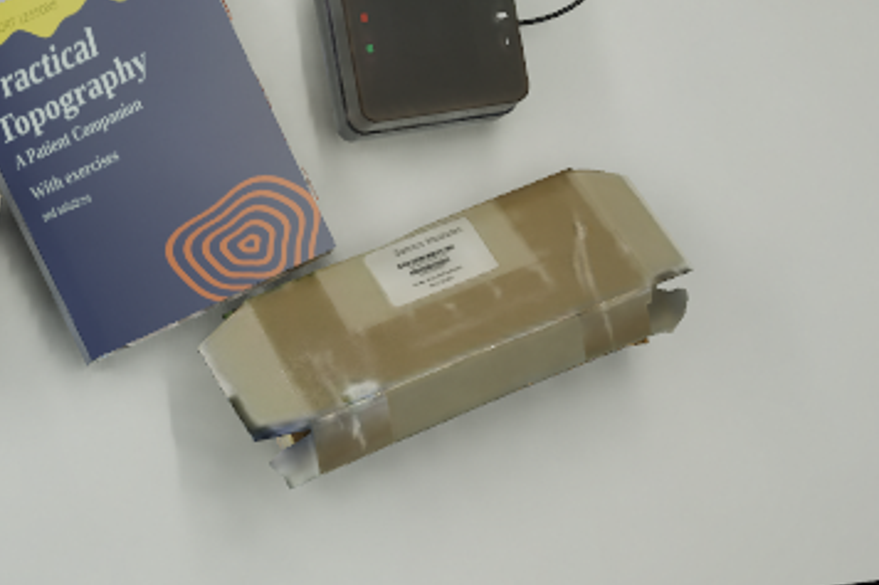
Question: Let me know the length of the cardboard box seen at x=576, y=290. Report lengths in meters. No need to be exact. Format: JSON
Answer: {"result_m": 0.3}

Question: Could you estimate how far the dark grey electronic box seen at x=391, y=25 is from the camera in meters? No need to be exact. Format: JSON
Answer: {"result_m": 1.6}

Question: need distance the blue book seen at x=117, y=72 to the cardboard box seen at x=576, y=290
Report lengths in meters. No need to be exact. Format: JSON
Answer: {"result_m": 0.3}

